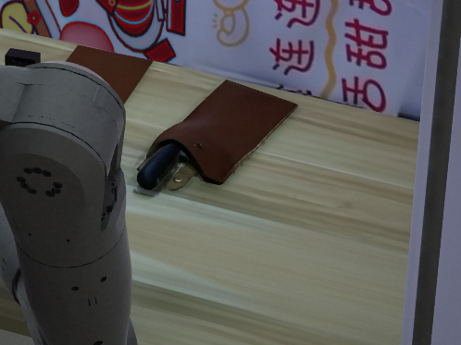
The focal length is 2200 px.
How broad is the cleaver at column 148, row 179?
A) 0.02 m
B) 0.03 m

B

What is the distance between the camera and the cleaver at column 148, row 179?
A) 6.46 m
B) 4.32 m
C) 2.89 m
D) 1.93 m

C

